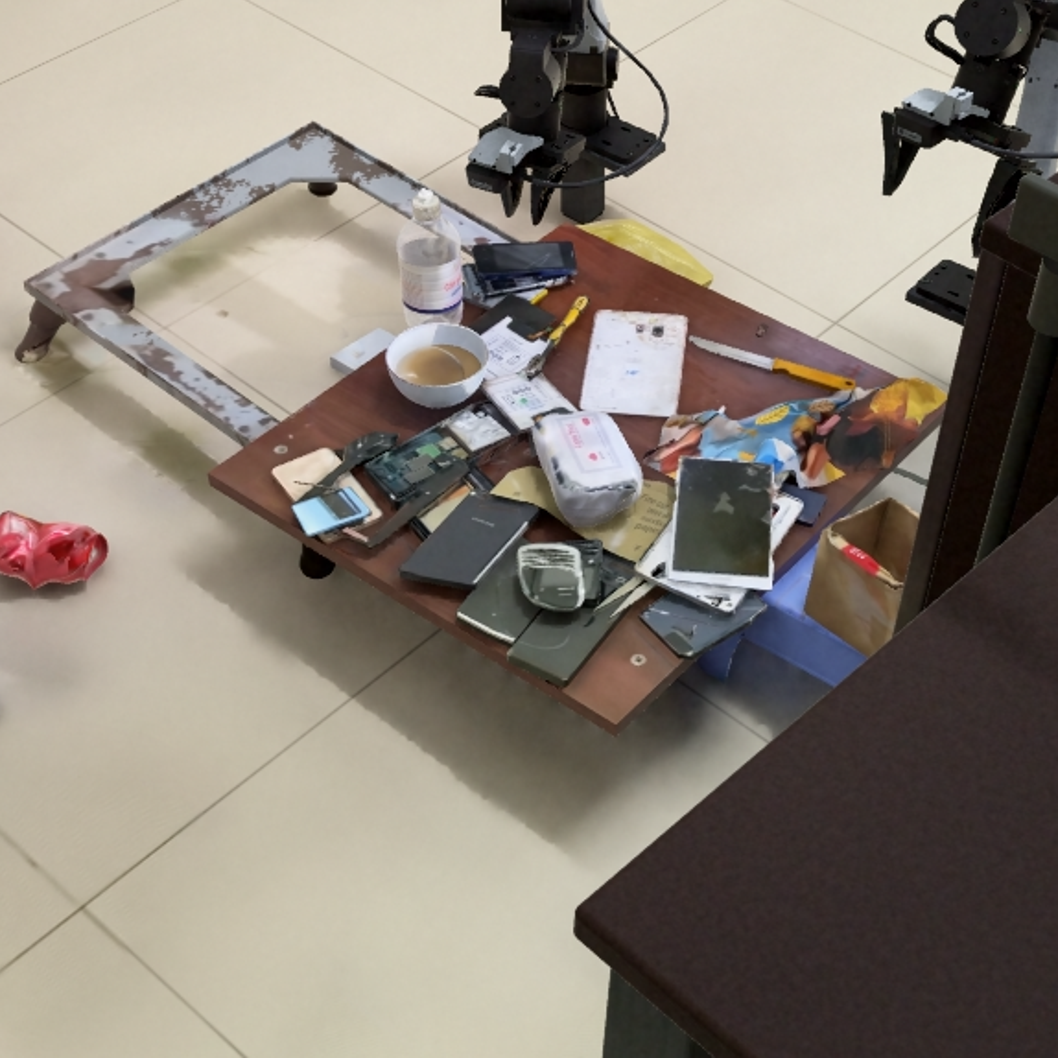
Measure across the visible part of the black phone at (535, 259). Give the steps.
Physical size ≈ 11.8 cm
Opposite edges: (473, 262), (574, 258)
Apparent size = √((574 - 473)² + (262 - 258)²) = 101 px
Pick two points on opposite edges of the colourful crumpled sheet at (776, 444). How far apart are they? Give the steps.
Physical size ≈ 30.2 cm
Opposite edges: (647, 465), (921, 422)
Apparent size = √((921 - 647)² + (465 - 422)²) = 277 px
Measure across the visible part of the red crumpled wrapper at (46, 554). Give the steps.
Physical size ≈ 6.8 cm
Opposite edges: (40, 586), (53, 523)
Apparent size = √((53 - 40)² + (586 - 523)²) = 64 px
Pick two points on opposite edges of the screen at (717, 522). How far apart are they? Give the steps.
Physical size ≈ 9.9 cm
Opposite edges: (673, 519), (771, 526)
Apparent size = √((771 - 673)² + (526 - 519)²) = 98 px
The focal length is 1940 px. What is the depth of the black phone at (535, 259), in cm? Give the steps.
Depth = focal length · physical size / apparent size = 1940 · 11.8 / 101 = 226.7 cm
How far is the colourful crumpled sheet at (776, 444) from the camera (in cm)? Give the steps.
Depth = focal length · physical size / apparent size = 1940 · 30.2 / 277 = 211.5 cm
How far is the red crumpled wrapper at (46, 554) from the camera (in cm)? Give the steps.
Depth = focal length · physical size / apparent size = 1940 · 6.8 / 64 = 206.1 cm
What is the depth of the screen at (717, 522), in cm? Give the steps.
Depth = focal length · physical size / apparent size = 1940 · 9.9 / 98 = 196.0 cm
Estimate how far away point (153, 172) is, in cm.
263.9
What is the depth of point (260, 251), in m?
2.520
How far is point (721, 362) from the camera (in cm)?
215.9
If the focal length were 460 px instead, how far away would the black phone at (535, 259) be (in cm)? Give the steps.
Depth = focal length · physical size / apparent size = 460 · 11.8 / 101 = 53.7 cm
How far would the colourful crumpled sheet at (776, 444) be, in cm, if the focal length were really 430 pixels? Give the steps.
Depth = focal length · physical size / apparent size = 430 · 30.2 / 277 = 46.9 cm
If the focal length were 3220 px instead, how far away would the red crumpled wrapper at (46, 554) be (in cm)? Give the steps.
Depth = focal length · physical size / apparent size = 3220 · 6.8 / 64 = 342.1 cm
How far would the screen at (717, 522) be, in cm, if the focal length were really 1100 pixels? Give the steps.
Depth = focal length · physical size / apparent size = 1100 · 9.9 / 98 = 111.1 cm
